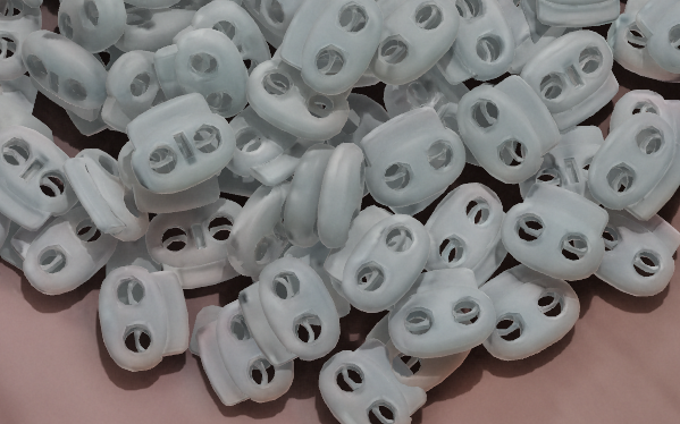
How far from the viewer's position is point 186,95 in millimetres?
463

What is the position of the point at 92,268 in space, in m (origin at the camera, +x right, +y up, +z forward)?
(-0.052, -0.012, 0.470)

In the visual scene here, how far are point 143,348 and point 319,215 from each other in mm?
46

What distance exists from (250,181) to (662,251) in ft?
0.29

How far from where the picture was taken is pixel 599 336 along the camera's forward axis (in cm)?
47.9

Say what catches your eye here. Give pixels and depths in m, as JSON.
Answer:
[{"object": "cord lock", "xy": [265, 314], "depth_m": 0.465}]

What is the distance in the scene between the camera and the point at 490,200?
477 mm

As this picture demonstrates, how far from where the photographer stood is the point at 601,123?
0.49 meters

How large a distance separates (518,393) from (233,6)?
101 mm

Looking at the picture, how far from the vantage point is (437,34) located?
46.5cm

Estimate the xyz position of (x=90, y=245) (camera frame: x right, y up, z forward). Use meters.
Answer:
(-0.052, -0.007, 0.470)

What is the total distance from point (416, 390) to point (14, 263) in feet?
0.29

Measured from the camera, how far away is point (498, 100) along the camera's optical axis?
1.546 feet

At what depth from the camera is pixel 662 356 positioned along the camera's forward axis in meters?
0.48

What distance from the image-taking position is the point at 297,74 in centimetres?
46.6
